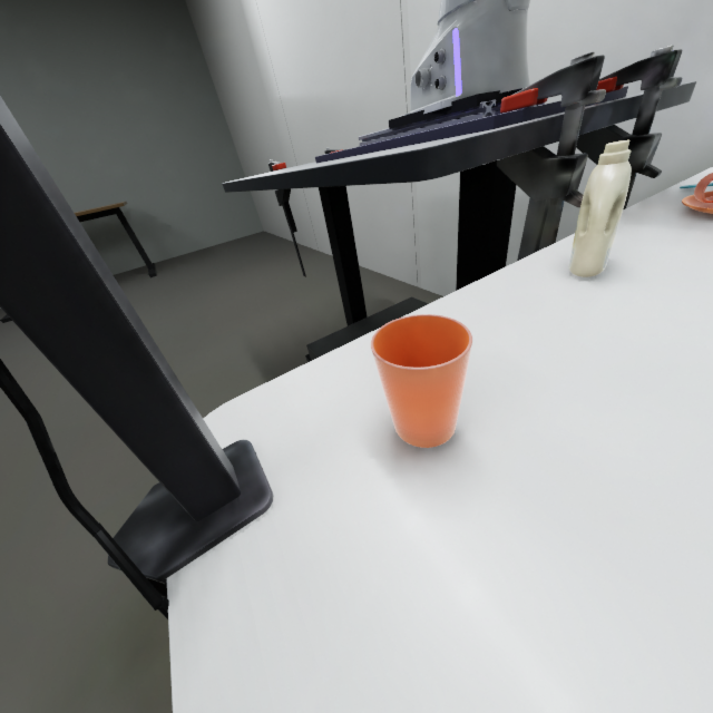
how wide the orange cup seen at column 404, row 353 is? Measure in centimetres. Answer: 3.6
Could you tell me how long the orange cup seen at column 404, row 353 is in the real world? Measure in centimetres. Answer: 6.1
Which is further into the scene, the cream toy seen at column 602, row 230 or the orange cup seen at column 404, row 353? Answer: cream toy
